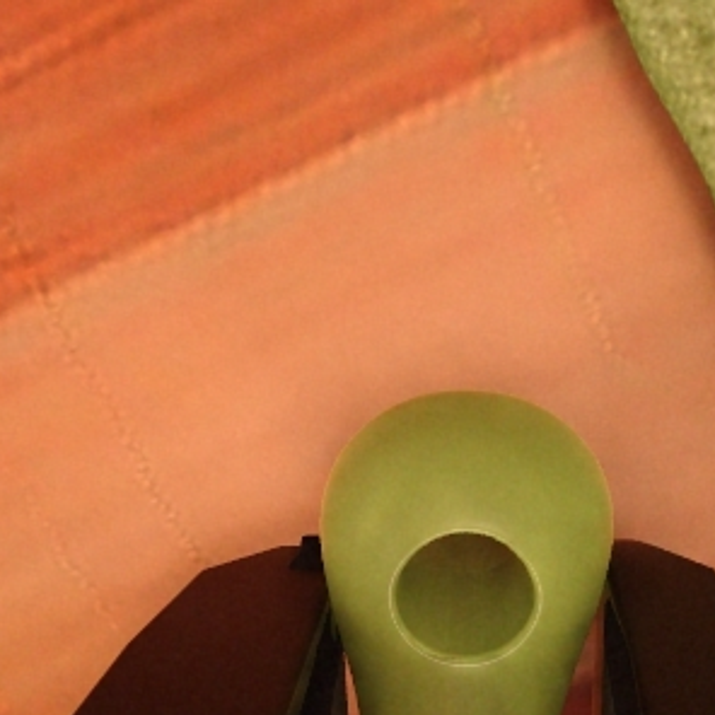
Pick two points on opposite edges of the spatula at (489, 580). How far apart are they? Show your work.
Real size ≈ 2.0 cm
Opposite edges: (326, 580), (603, 580)
Apparent size = 603 - 326 = 277 px
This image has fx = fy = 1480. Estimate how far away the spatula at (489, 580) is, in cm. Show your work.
Depth = focal length · real size / apparent size = 1480 · 2.0 / 277 = 10.7 cm
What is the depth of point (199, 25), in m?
0.124
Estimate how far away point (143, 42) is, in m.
0.125
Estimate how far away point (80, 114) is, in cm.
12.7
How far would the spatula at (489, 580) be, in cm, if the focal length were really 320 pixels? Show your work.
Depth = focal length · real size / apparent size = 320 · 2.0 / 277 = 2.3 cm
